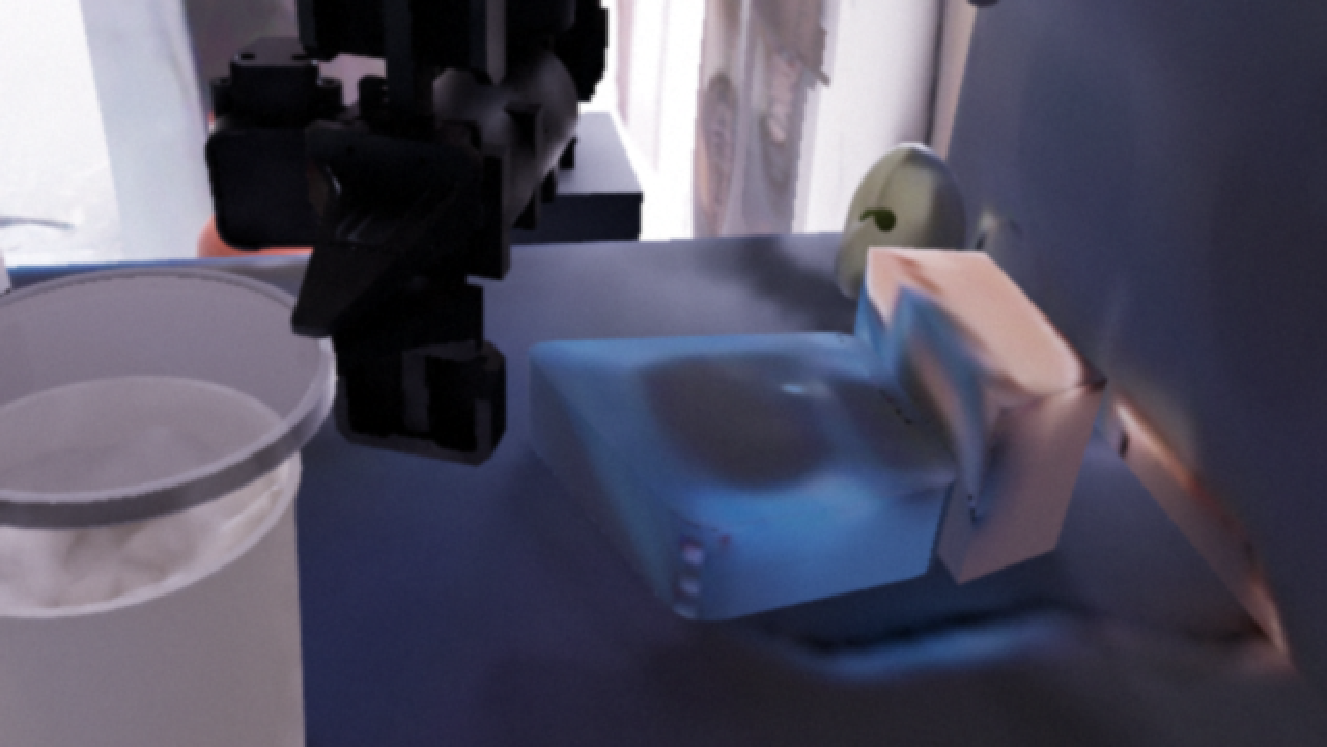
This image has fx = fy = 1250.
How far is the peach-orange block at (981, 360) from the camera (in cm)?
59.2
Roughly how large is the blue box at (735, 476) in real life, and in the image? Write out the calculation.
Real size ≈ 17.9 cm
Endpoints: (562, 482), (955, 469)
Apparent size = sqrt((955 - 562)^2 + (482 - 469)^2) = 393 px
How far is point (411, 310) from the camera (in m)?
0.40
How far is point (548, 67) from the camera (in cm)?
50.6
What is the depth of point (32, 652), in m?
0.33
